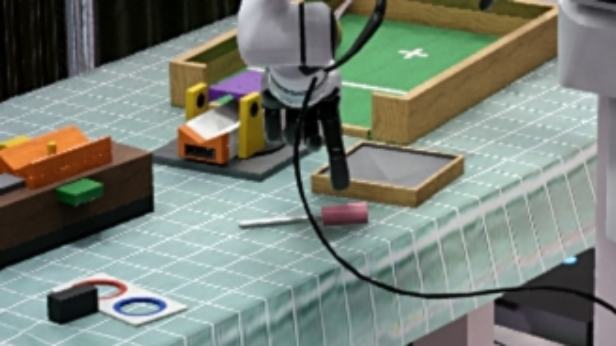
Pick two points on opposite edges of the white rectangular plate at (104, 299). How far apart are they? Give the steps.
Actual size ≈ 12.7 cm
Opposite edges: (47, 297), (180, 303)
Size in pixels = sqrt((180 - 47)^2 + (303 - 297)^2) = 133 px
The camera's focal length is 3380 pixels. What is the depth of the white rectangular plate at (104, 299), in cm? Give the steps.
Depth = focal length * actual size / size in pixels = 3380 * 12.7 / 133 = 322.8 cm
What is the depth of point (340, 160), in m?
3.31
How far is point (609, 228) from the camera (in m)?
3.34
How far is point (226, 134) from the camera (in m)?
3.52
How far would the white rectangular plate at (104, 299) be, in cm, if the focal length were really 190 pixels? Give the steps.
Depth = focal length * actual size / size in pixels = 190 * 12.7 / 133 = 18.1 cm
